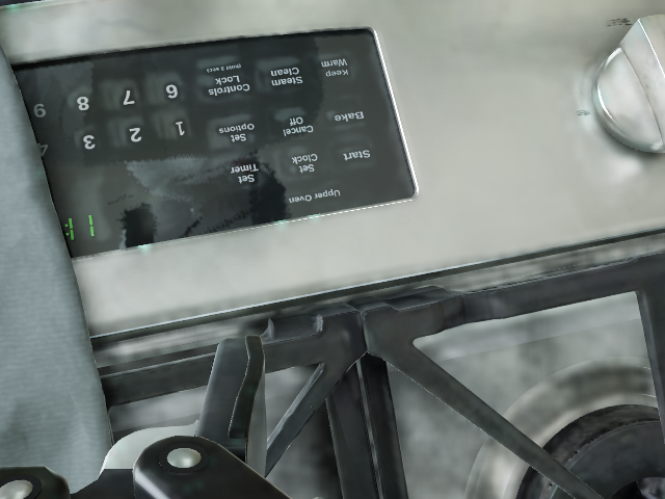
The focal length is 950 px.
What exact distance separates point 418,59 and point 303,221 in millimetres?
93

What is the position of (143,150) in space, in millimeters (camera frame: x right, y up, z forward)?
(-79, 41, 397)

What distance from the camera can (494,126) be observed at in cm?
41.5

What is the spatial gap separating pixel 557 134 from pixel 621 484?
168 mm

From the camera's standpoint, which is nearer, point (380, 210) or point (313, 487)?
point (380, 210)

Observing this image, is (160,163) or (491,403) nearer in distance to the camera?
(160,163)

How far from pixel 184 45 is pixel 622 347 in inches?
10.36

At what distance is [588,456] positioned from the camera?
0.441m

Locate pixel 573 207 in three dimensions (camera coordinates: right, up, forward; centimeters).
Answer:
(10.4, 1.8, 40.9)

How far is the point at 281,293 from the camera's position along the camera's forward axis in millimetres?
382

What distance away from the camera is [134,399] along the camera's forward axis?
1.193 feet

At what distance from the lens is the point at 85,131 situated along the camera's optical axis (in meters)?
0.396

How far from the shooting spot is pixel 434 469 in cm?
46.7

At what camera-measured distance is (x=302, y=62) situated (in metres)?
0.417

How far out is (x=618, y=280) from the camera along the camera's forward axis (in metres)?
0.401

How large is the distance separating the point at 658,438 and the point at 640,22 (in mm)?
193

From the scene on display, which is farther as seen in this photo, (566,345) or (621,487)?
(566,345)

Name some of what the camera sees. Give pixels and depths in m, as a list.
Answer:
- range knob [641,108]: 0.412 m
